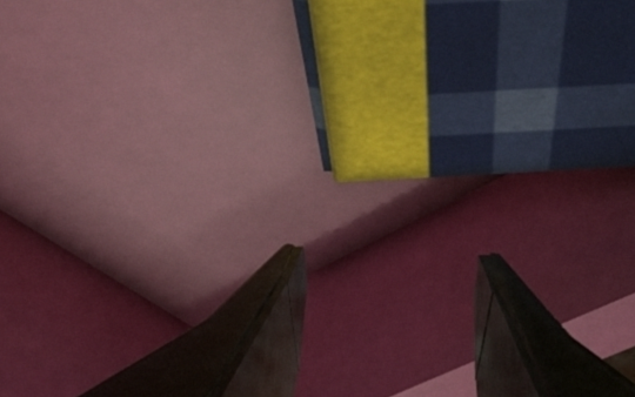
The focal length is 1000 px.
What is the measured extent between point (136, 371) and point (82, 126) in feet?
0.606

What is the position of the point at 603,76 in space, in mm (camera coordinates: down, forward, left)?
(-27, 220, -64)

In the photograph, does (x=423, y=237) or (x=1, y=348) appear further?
(x=423, y=237)

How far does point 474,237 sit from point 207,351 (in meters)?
0.188

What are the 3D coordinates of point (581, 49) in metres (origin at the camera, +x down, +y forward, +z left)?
(-0.032, 0.214, -0.057)

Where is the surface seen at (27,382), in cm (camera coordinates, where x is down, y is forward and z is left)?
(4.9, 27.7, 7.7)

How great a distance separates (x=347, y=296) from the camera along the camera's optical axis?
30.4cm

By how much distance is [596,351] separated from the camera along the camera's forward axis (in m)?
0.256

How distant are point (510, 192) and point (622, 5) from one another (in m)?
0.088

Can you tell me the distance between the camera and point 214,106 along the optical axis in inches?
10.50

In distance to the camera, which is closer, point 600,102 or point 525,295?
point 525,295

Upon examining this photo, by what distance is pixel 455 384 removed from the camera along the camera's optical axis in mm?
267

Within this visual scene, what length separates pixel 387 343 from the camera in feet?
0.926

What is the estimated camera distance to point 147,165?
28.3cm

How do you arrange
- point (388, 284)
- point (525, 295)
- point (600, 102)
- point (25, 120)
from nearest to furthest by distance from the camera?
1. point (525, 295)
2. point (600, 102)
3. point (25, 120)
4. point (388, 284)

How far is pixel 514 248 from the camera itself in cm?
27.0

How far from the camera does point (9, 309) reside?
0.283 m

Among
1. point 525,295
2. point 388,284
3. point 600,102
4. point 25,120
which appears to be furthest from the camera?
point 388,284

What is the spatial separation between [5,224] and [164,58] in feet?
0.256

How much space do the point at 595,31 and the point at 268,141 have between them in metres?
0.101

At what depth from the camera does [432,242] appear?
0.292 m

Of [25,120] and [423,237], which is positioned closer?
[25,120]

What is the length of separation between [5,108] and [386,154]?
3.98 inches
